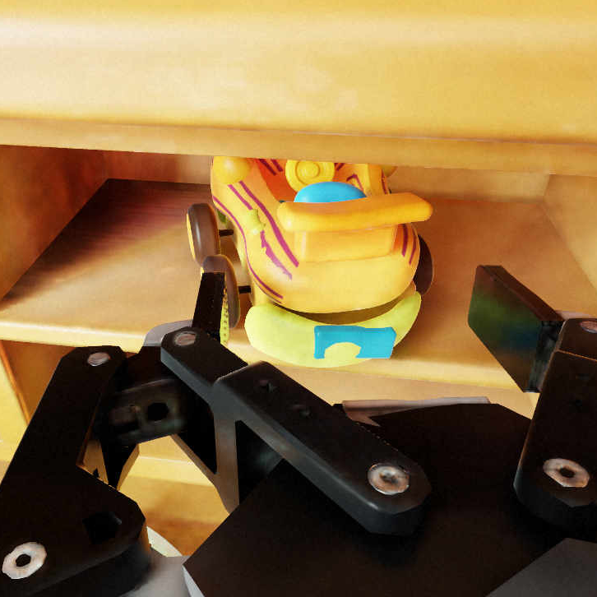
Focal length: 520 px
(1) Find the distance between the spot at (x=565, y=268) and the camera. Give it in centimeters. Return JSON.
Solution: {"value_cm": 24.2}
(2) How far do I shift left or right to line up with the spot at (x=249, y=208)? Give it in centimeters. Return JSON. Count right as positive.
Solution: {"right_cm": -3.1}
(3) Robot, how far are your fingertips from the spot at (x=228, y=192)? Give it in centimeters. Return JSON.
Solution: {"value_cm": 6.1}
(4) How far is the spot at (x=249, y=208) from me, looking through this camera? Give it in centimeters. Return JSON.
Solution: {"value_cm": 19.3}
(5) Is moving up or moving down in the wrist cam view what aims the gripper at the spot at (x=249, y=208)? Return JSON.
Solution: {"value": "up"}
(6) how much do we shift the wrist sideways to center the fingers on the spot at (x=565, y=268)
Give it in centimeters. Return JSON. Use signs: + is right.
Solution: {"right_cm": 11.6}
